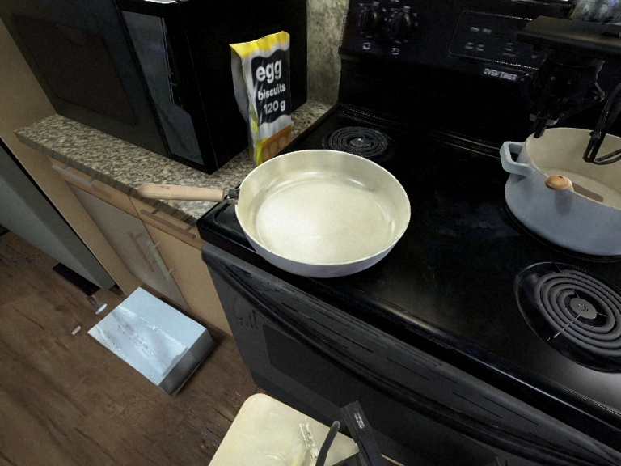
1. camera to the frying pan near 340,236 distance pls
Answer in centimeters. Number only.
52.4
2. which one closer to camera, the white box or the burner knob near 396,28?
burner knob
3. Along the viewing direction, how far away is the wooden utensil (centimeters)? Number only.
41.5
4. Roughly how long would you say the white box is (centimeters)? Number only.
42.1
